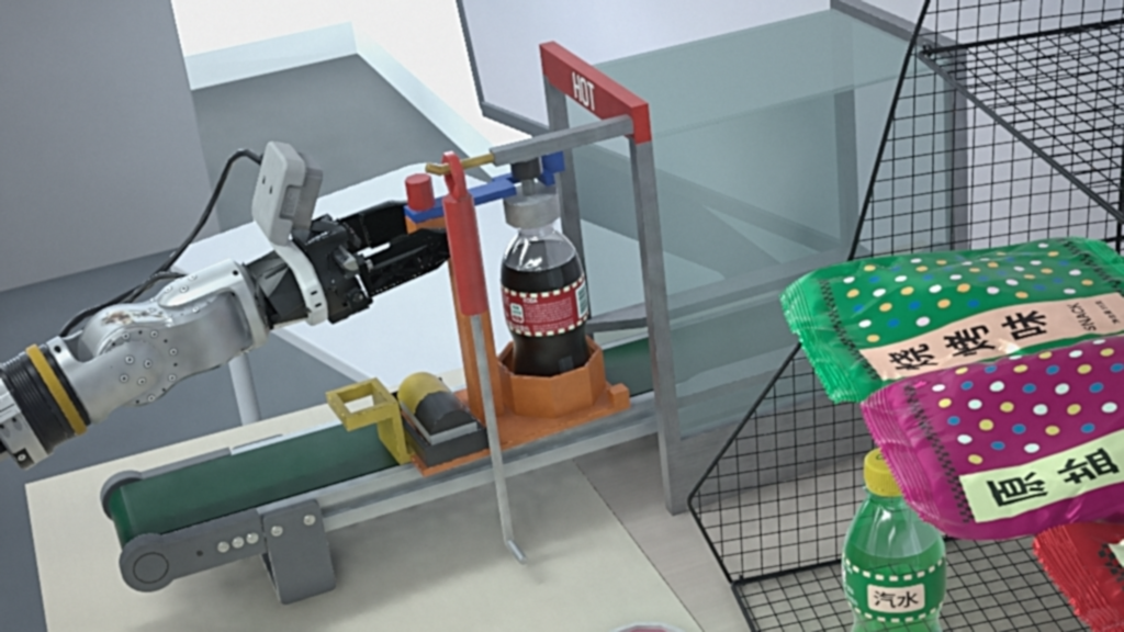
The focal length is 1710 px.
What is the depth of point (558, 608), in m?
1.150
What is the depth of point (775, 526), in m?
1.208
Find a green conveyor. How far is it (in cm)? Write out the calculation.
Position in the image: (199, 497)
Opposite edges: (285, 434), (323, 593)
Size in pixels = √((323 − 285)² + (593 − 434)²) = 163 px
Actual size ≈ 12.3 cm
Distance from the camera = focal length × actual size / size in pixels = 1710 × 12.3 / 163 = 129.0 cm
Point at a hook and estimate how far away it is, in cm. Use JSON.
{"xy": [474, 303], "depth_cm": 110.3}
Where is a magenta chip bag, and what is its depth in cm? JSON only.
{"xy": [1066, 444], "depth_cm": 80.1}
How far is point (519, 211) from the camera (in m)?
1.166
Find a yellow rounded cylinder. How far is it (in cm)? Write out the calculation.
Position in the image: (426, 380)
Opposite edges: (401, 408), (436, 377)
Size in pixels = √((436 − 401)² + (408 − 377)²) = 47 px
Actual size ≈ 3.3 cm
Distance from the camera = focal length × actual size / size in pixels = 1710 × 3.3 / 47 = 120.1 cm
